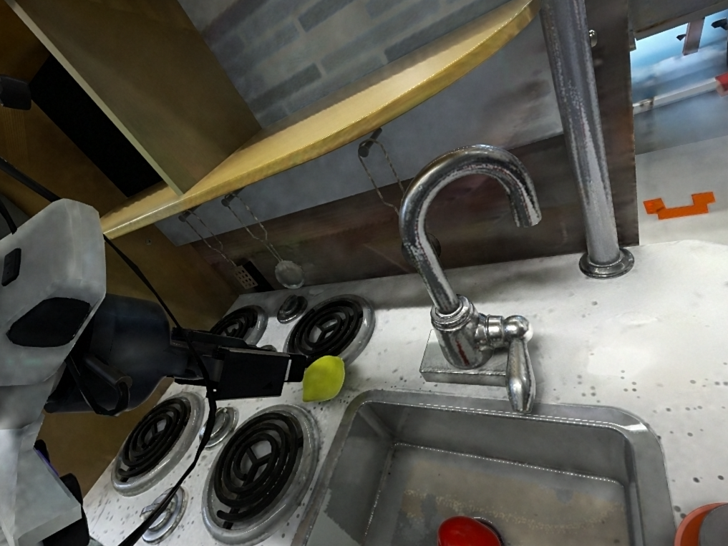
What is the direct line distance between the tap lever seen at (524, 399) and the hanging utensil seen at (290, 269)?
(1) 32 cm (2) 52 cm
(1) 32 cm
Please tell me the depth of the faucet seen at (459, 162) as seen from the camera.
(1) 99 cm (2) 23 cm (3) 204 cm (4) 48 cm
(2) 23 cm
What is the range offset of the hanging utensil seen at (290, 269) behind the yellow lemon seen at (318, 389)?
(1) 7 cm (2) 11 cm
(2) 11 cm
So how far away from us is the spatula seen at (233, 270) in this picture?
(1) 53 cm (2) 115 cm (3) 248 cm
(1) 53 cm
